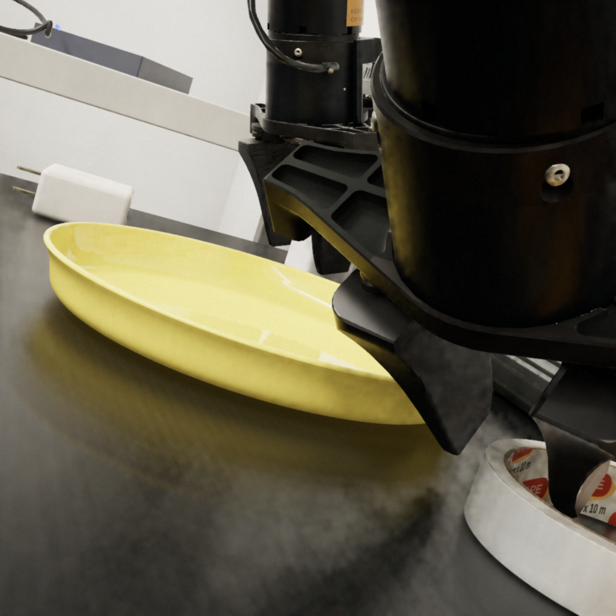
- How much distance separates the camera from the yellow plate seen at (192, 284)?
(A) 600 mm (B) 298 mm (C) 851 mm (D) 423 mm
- (D) 423 mm
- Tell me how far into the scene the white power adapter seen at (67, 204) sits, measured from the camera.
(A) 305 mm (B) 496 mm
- (B) 496 mm
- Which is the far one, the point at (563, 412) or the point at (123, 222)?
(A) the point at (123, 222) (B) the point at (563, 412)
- (A) the point at (123, 222)
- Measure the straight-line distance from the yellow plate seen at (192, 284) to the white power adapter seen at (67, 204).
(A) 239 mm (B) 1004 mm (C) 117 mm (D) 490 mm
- (C) 117 mm
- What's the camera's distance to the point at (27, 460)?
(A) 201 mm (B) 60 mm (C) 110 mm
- (A) 201 mm
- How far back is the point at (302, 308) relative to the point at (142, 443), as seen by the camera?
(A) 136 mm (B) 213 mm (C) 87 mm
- (B) 213 mm
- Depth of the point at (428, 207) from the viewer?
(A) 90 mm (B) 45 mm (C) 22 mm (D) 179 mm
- (D) 179 mm
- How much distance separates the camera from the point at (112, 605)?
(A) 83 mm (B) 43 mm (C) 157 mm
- (C) 157 mm
